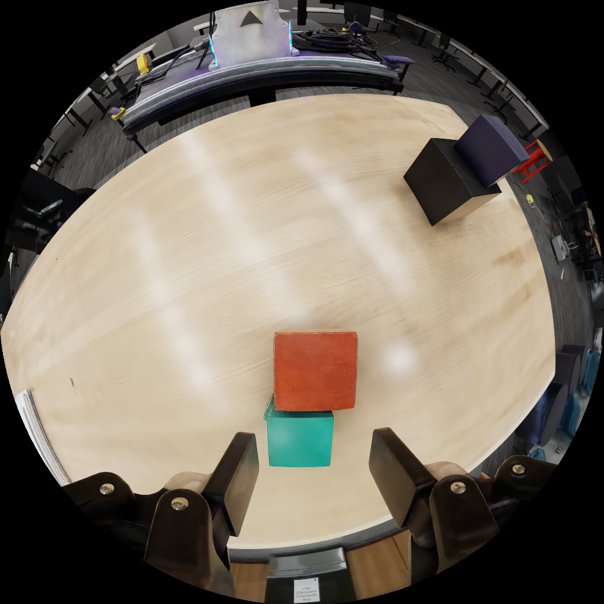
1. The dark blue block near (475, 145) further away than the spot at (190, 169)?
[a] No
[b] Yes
[a] No
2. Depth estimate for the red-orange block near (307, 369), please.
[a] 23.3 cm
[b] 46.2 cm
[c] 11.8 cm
[c] 11.8 cm
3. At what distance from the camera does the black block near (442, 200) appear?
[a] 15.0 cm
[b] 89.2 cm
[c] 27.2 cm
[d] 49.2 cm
[a] 15.0 cm
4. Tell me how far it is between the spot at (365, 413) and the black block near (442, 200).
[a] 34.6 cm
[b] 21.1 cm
[b] 21.1 cm
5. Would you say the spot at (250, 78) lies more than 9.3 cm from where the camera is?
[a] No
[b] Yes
[b] Yes
